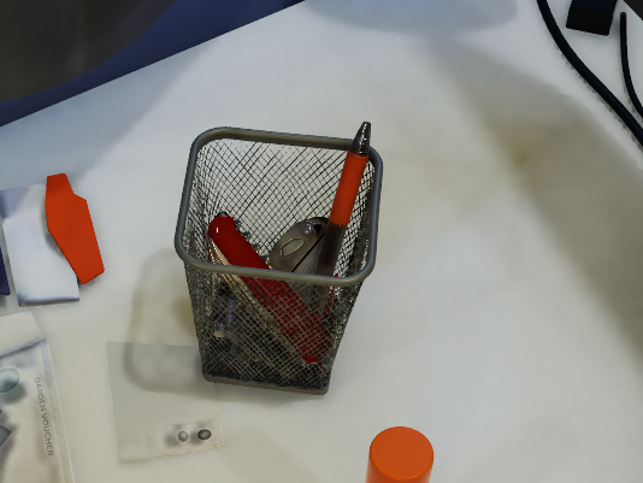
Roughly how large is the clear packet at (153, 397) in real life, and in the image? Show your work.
Actual size: about 5.5 cm
Edges: (113, 402), (215, 391)
Size in pixels = sqrt((215 - 113)^2 + (402 - 391)^2) = 103 px
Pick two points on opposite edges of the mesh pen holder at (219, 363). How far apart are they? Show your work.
Actual size: about 13.8 cm
Edges: (259, 387), (287, 132)
Size in pixels = sqrt((287 - 259)^2 + (387 - 132)^2) = 257 px
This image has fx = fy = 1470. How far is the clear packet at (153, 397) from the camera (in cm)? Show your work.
Distance from the camera = focal length * actual size / size in pixels = 1470 * 5.5 / 103 = 78.5 cm
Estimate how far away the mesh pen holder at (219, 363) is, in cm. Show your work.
Distance from the camera = focal length * actual size / size in pixels = 1470 * 13.8 / 257 = 78.9 cm
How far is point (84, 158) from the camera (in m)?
0.903
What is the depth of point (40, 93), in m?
0.930
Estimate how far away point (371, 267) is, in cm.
70.2
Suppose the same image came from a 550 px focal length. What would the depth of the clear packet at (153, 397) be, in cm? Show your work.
Distance from the camera = focal length * actual size / size in pixels = 550 * 5.5 / 103 = 29.4 cm
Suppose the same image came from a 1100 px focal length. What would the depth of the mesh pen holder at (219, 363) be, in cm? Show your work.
Distance from the camera = focal length * actual size / size in pixels = 1100 * 13.8 / 257 = 59.1 cm
